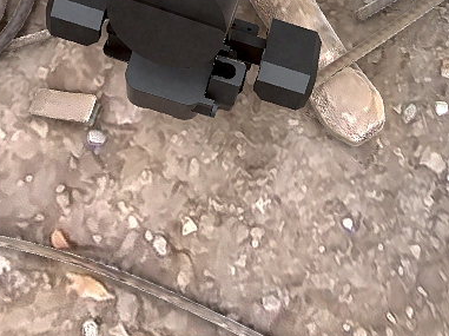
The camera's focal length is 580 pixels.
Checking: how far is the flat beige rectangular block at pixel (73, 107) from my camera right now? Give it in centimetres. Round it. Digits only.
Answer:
49
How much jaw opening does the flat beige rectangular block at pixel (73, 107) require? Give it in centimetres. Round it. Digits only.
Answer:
2
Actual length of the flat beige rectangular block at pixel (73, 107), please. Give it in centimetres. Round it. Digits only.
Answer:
5
